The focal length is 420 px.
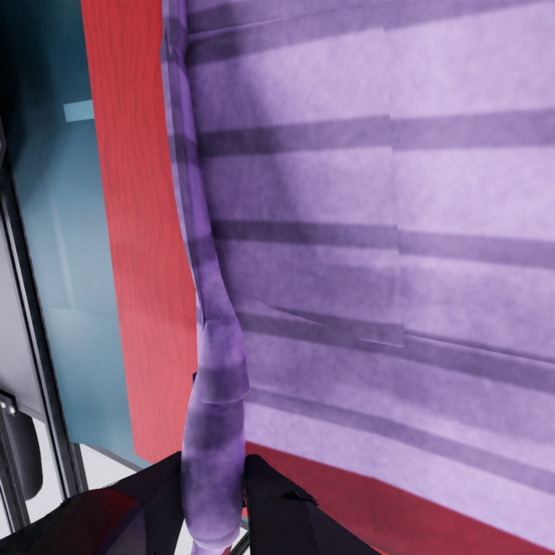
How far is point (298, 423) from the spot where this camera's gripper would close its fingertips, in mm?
40

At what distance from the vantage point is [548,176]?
86 millimetres

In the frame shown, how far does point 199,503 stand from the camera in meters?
0.086

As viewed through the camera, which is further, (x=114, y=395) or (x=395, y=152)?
(x=114, y=395)

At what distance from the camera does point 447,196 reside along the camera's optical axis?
0.320ft

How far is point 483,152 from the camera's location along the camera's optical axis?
0.299ft

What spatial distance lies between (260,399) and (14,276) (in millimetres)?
324

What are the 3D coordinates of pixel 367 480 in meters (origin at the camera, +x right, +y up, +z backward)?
(0.028, -0.063, -0.131)

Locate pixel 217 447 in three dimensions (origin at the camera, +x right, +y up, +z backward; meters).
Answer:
(-0.012, -0.035, -0.087)

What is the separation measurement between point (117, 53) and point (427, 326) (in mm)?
138

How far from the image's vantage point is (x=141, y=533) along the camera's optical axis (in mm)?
68

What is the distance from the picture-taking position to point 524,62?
0.274 ft

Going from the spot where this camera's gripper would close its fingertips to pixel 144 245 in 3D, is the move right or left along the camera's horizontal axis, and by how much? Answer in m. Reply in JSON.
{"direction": "left", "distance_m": 0.038}

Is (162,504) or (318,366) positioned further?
(318,366)

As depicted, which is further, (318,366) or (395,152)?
(318,366)

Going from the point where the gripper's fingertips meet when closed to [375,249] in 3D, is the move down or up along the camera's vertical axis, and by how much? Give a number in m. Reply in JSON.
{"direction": "up", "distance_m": 0.052}

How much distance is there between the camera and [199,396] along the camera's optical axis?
3.66 inches

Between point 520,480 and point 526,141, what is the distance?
8.0 centimetres

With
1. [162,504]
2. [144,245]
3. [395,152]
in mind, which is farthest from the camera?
[144,245]

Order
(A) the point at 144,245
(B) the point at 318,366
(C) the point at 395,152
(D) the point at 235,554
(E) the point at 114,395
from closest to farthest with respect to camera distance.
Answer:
(C) the point at 395,152
(B) the point at 318,366
(A) the point at 144,245
(E) the point at 114,395
(D) the point at 235,554

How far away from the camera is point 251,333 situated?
0.135 metres

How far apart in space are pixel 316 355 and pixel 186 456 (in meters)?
0.051

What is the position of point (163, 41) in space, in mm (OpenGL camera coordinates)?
(-30, 62, -111)

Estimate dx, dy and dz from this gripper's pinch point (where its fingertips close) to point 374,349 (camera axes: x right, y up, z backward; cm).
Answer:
(4.1, 2.4, -1.5)

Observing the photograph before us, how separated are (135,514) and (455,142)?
0.311 feet

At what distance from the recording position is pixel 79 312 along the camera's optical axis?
364 mm
